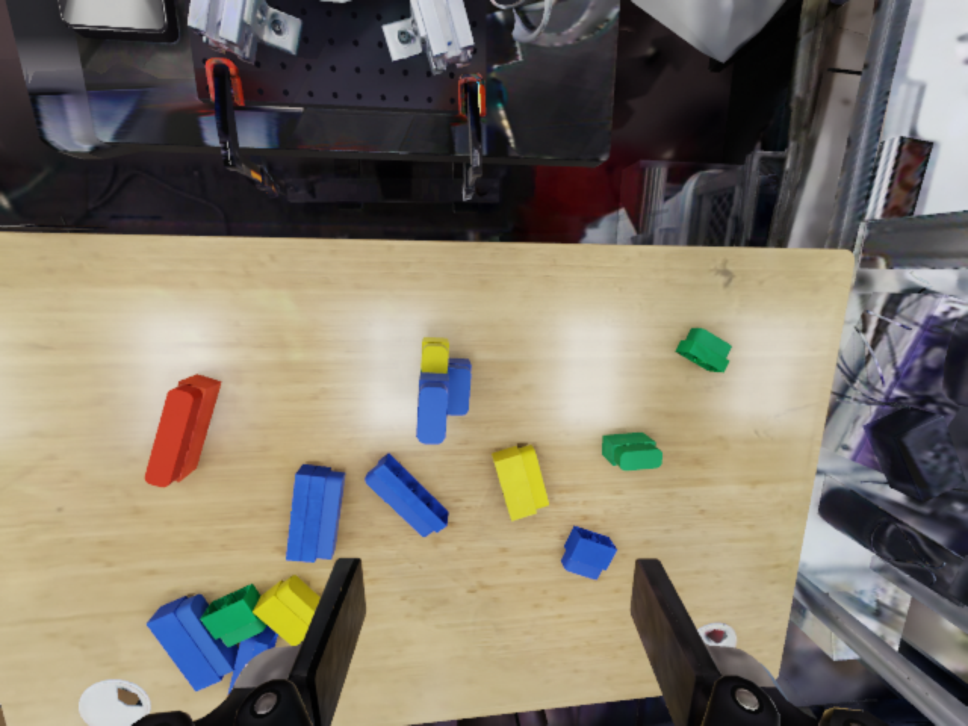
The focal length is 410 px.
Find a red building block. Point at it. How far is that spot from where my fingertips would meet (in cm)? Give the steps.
Where the fingertips would meet: pixel (497, 556), depth: about 14.3 cm
Red building block: pixel (182, 433), depth: about 47.8 cm
Forward = object depth - fingertip depth = 47.8 - 14.3 = 33.5 cm
Right of the fingertips: about -35.4 cm
Down from the fingertips: about 1.4 cm
Distance = sqrt(forward^2 + right^2 + down^2) = sqrt(33.5^2 + (-35.4)^2 + 1.4^2) = 48.8 cm
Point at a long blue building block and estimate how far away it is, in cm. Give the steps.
Pixel: (427, 513)
Edges: (395, 510), (421, 484)
Size in the image = sqrt((421 - 395)^2 + (510 - 484)^2) = 37 px
Actual size: about 5.0 cm
Distance from the camera = focal length * actual size / size in the image = 410 * 5.0 / 37 = 55.4 cm
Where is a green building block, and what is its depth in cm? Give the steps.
Pixel: (714, 351)
Edges: (686, 338), (728, 363)
Size in the image = sqrt((728 - 686)^2 + (363 - 338)^2) = 49 px
Actual size: about 6.5 cm
Distance from the camera = focal length * actual size / size in the image = 410 * 6.5 / 49 = 54.4 cm
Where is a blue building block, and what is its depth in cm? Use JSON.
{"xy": [339, 483], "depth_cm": 54.3}
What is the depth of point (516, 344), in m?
0.564
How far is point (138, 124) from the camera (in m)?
0.441
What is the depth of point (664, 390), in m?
0.604
